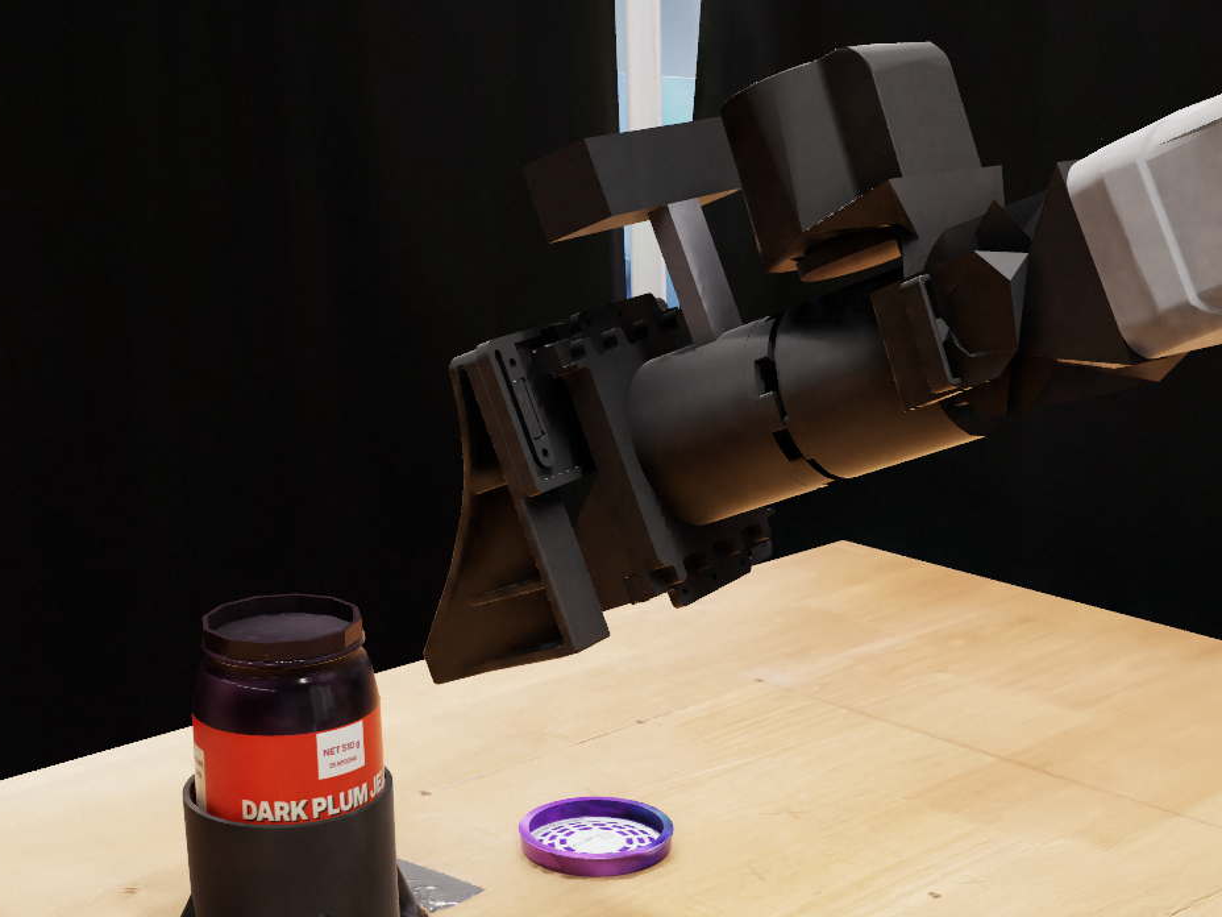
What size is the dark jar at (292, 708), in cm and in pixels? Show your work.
Physical span ≈ 7.0 cm
Edge pixels: (192, 714), (380, 704)
Span in pixels = sqrt((380 - 192)^2 + (714 - 704)^2) = 188 px
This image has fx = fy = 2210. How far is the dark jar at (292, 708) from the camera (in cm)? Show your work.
Depth = focal length * physical span / span in pixels = 2210 * 7.0 / 188 = 82.3 cm
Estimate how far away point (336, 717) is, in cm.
81.3
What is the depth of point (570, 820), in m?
0.979
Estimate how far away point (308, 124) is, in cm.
140.7
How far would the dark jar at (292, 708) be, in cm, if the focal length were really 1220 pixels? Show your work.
Depth = focal length * physical span / span in pixels = 1220 * 7.0 / 188 = 45.4 cm
